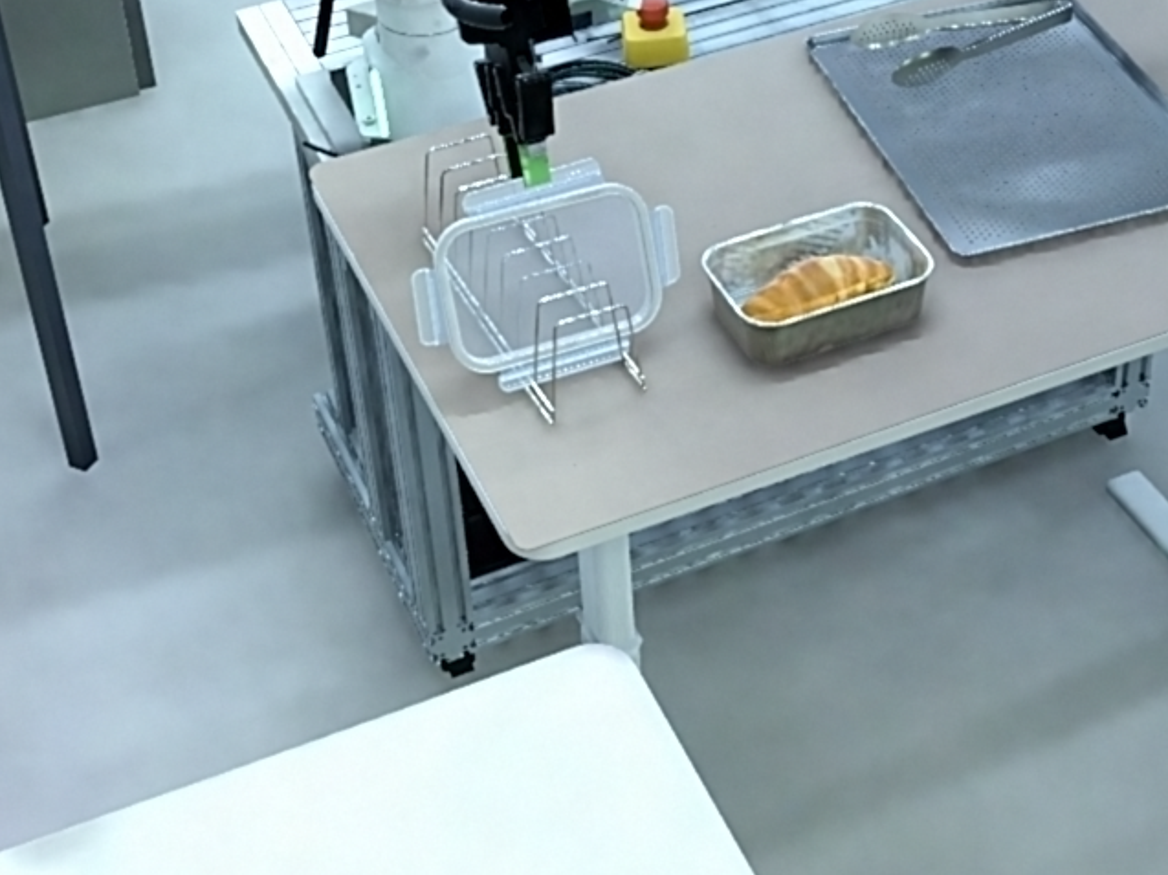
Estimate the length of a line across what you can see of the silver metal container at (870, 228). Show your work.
Real span: about 19.5 cm
Edge pixels: (717, 313), (925, 251)
Span in the image = sqrt((925 - 717)^2 + (313 - 251)^2) = 217 px
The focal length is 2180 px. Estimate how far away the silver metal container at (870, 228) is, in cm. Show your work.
Depth = focal length * real span / span in the image = 2180 * 19.5 / 217 = 195.9 cm
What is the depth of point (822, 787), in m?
2.56
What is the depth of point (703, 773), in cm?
258.1
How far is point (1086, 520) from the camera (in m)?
2.92
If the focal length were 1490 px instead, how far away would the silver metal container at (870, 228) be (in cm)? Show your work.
Depth = focal length * real span / span in the image = 1490 * 19.5 / 217 = 133.9 cm
